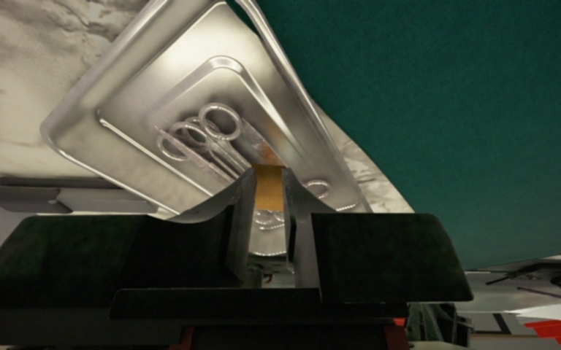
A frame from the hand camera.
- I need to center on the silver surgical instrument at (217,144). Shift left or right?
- Going by the photo, left.
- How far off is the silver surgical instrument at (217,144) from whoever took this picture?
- It's roughly 15.1 cm from the lens.
